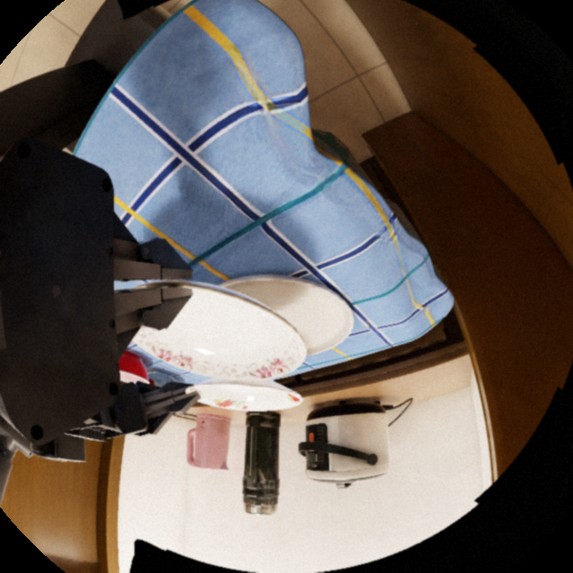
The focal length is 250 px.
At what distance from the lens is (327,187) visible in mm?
173

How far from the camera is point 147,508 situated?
810mm

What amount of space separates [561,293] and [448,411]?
0.561 m

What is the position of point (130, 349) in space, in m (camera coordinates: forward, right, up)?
(0.470, -0.348, -0.140)

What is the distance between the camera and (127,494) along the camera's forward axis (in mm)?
778

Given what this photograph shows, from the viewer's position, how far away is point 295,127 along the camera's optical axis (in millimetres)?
141

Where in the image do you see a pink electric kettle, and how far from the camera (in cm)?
(218, 442), 78.6 cm

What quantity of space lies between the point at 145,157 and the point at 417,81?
71.9 centimetres

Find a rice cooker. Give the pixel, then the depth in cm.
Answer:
(341,429), 49.2 cm

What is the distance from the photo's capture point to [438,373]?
0.415 metres

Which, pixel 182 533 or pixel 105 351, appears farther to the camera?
pixel 182 533

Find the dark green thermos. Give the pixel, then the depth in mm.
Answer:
[261,465], 586 mm

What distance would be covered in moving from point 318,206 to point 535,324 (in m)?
0.351

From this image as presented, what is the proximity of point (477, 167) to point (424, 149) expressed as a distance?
0.586ft

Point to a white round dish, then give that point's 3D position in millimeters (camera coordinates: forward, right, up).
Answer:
(257, 341), at (245, -29, -55)

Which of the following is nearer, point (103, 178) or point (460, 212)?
point (103, 178)

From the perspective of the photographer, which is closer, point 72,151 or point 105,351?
point 105,351

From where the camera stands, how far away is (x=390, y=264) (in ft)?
0.814

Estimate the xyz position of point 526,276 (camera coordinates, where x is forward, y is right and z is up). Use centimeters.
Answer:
(26.0, 37.3, 1.5)

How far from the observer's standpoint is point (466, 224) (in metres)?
0.372

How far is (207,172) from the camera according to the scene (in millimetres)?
162
